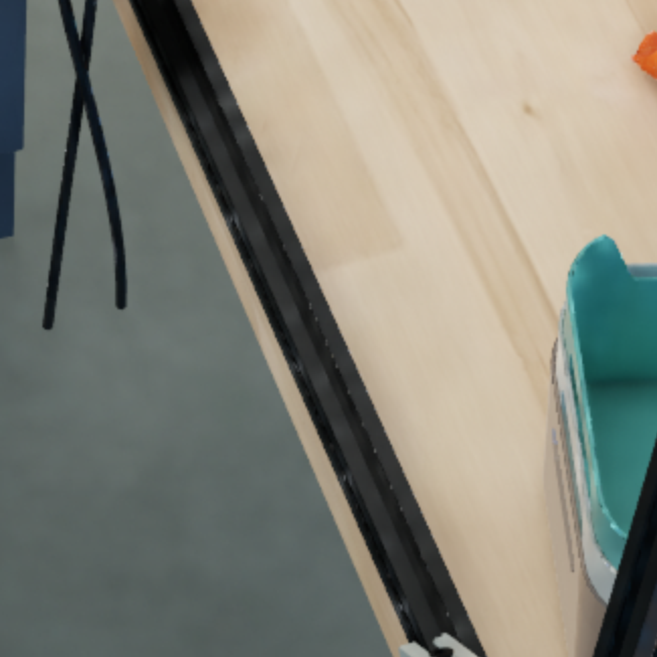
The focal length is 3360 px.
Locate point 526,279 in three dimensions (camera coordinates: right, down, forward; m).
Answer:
(0.080, -0.020, 1.360)

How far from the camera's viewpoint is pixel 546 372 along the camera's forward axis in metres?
1.334

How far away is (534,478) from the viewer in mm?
1304

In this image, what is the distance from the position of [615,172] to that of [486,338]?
0.343 feet

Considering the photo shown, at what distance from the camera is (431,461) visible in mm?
1305

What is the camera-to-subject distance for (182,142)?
1416 millimetres

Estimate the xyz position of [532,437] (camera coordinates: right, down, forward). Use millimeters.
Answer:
(80, 43, 1315)

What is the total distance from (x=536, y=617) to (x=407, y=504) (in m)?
0.065

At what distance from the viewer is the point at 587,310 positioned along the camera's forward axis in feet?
4.050

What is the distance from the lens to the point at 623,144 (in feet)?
4.612

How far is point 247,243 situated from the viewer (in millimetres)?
1338

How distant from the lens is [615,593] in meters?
0.995

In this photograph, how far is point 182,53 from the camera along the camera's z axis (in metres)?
1.389

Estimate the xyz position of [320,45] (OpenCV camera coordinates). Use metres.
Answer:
(-0.003, -0.120, 1.423)
